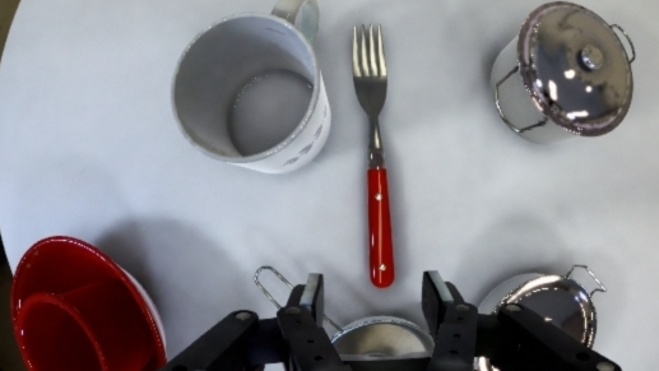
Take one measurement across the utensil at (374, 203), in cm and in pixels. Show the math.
Actual size: about 15.5 cm
Opposite edges: (370, 76), (378, 288)
Size in pixels = sqrt((378 - 370)^2 + (288 - 76)^2) = 212 px
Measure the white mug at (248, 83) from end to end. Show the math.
Actual size: about 8.7 cm
Opposite edges: (241, 12), (257, 170)
Size in pixels = sqrt((257 - 241)^2 + (170 - 12)^2) = 159 px
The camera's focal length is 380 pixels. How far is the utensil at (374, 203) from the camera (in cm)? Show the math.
Distance = focal length * actual size / size in pixels = 380 * 15.5 / 212 = 27.8 cm
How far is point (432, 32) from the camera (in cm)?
29.1
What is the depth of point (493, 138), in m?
0.280
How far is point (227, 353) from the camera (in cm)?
10.2
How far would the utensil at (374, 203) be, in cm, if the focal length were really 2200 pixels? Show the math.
Distance = focal length * actual size / size in pixels = 2200 * 15.5 / 212 = 160.8 cm
